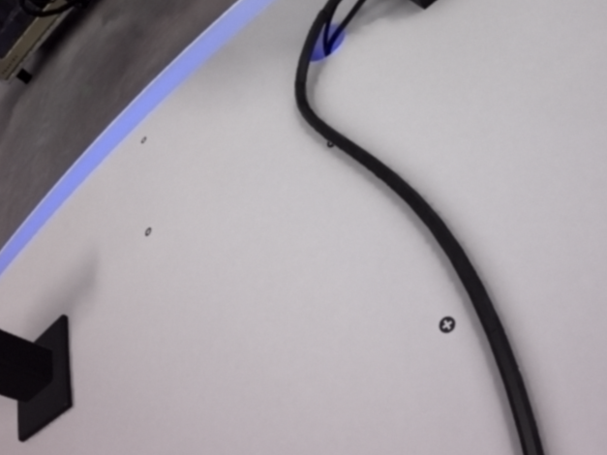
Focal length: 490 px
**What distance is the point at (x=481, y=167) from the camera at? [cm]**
About 15.0 centimetres.

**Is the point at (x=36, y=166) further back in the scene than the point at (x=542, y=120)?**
Yes.

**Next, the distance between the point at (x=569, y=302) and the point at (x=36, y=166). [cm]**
About 47.6 centimetres.

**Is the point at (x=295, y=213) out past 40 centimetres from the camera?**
No.

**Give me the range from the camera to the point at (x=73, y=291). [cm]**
About 27.0 centimetres.

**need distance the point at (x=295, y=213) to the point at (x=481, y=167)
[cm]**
About 7.4 centimetres.

